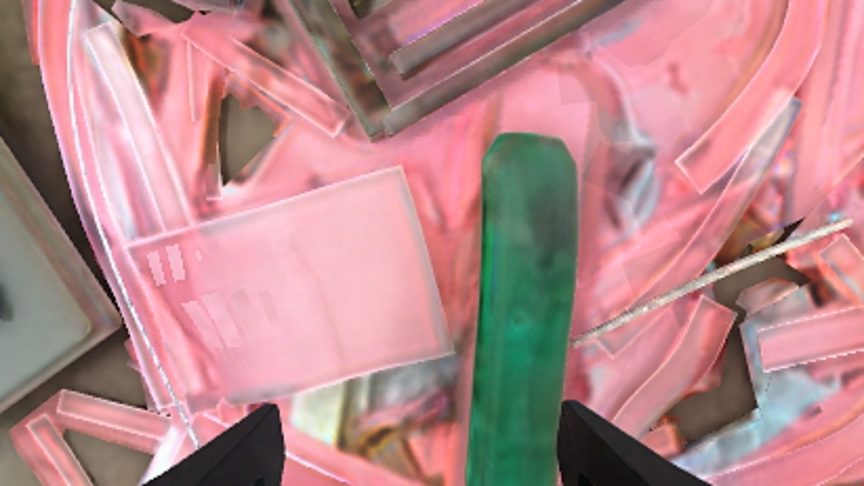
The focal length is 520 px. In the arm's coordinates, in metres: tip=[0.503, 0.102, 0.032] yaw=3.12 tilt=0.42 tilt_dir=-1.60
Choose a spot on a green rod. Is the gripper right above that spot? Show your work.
Green rod: at (522, 318)
Where the gripper would land: (419, 358)
Offset right in the picture ≈ 0.032 m
Offset up in the picture ≈ 0.017 m
Picture right, in the arm's axes = (cos(yaw), sin(yaw)) = (cos(3.12), sin(3.12)) = (-1.000, 0.022)
Picture up, in the arm's axes = (-sin(yaw), cos(yaw)) = (-0.022, -1.000)
Move = offset right × picture right + offset up × picture up = 0.032 × (-1.000, 0.022) + 0.017 × (-0.022, -1.000) = (-0.032, -0.016) m
New position = tip + move = (0.503, 0.102) + (-0.032, -0.016) = (0.471, 0.086) m
Distance to move = √((-0.032)² + (-0.016)²) = 0.036 m
Lined up (within 0.02 m)? 0.036 ≥ 0.02, so no
